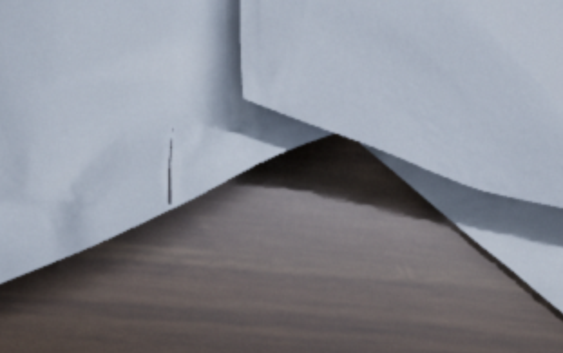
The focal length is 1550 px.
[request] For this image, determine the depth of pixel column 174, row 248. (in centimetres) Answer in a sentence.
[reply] The distance from the camera to pixel column 174, row 248 is 45.2 cm.
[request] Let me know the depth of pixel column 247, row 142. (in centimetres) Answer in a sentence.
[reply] Relative to the camera, pixel column 247, row 142 sits at a depth of 43.1 cm.
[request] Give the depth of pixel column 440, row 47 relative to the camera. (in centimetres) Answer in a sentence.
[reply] The distance from the camera to pixel column 440, row 47 is 44.5 cm.
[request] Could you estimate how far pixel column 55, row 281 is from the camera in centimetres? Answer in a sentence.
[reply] Pixel column 55, row 281 has a depth from the camera of 44.5 cm.
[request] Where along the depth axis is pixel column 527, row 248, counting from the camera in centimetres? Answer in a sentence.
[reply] The distance from the camera to pixel column 527, row 248 is 46.8 cm.
